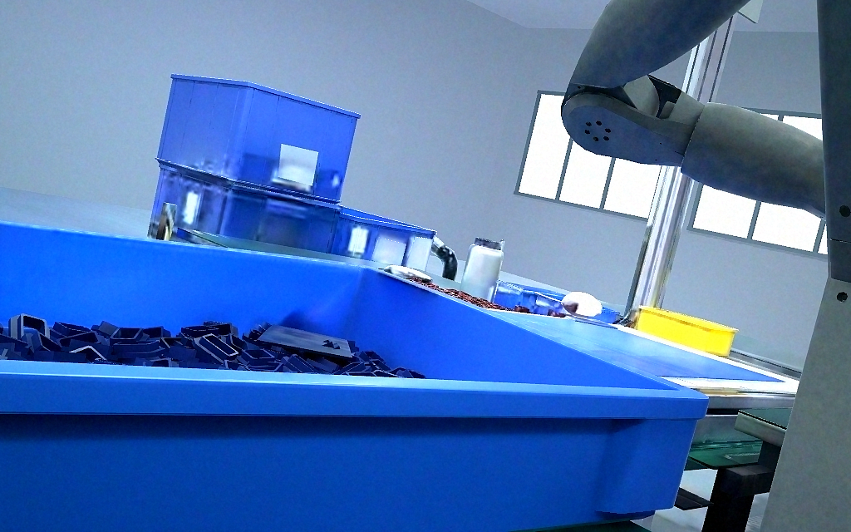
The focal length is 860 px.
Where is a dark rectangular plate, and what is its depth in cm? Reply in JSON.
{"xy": [295, 343], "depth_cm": 63.3}
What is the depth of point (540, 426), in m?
0.424
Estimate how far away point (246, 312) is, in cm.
69.8
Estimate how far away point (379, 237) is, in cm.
238.6
